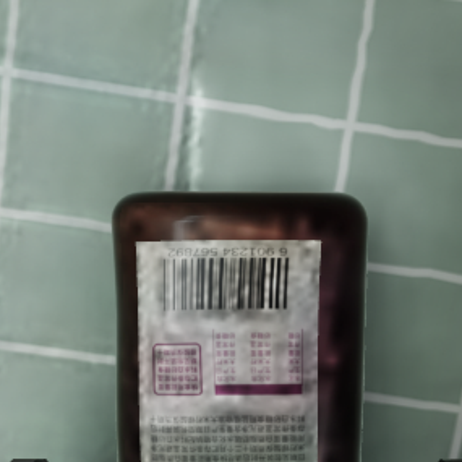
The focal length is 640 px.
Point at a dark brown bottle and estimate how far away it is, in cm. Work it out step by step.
Position in the image: (284, 399)
Endpoints: (115, 387), (362, 387)
Size in the image = 362 - 115 = 247 px
Real size ≈ 5.9 cm
Distance from the camera = focal length × real size / size in the image = 640 × 5.9 / 247 = 15.3 cm
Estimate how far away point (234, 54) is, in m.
0.18
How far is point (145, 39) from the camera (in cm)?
17.5
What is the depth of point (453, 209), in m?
0.18
